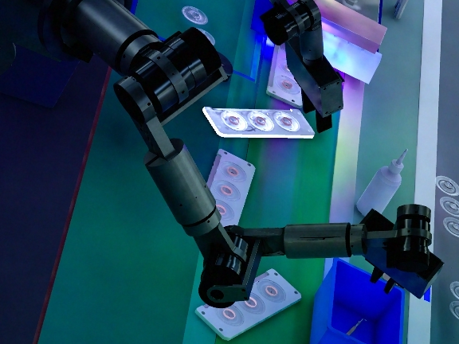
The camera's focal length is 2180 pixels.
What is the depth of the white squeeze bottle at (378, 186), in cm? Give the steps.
Actual size ≈ 4.7 cm
Edges: (370, 181), (392, 195)
Apparent size = √((392 - 370)² + (195 - 181)²) = 26 px
Distance = focal length · actual size / apparent size = 2180 · 4.7 / 26 = 394.1 cm
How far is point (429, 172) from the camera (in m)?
4.151
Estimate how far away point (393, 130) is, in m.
4.215
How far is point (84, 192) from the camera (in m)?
3.647
